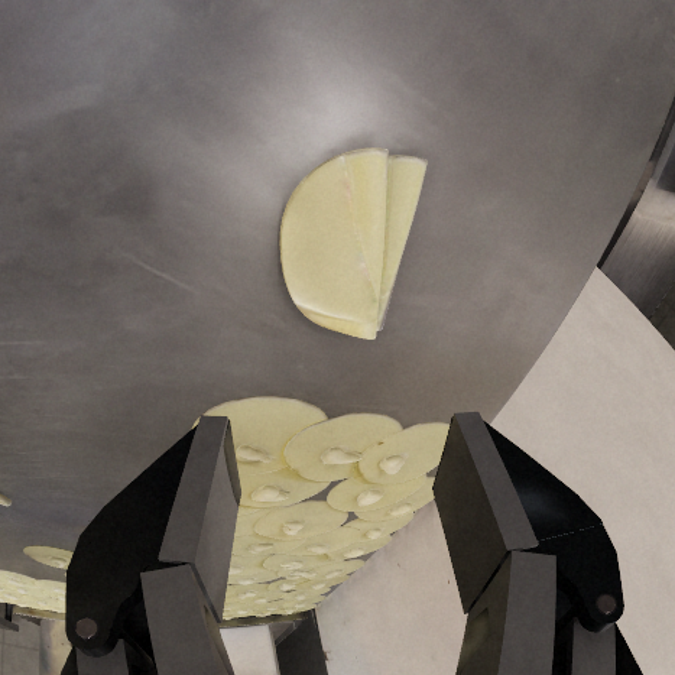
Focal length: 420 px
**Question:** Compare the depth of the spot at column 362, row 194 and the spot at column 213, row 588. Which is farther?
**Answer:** spot at column 362, row 194

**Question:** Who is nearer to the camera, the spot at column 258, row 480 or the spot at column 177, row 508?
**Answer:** spot at column 177, row 508

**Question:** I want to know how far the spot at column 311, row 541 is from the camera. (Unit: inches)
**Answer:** 16.3

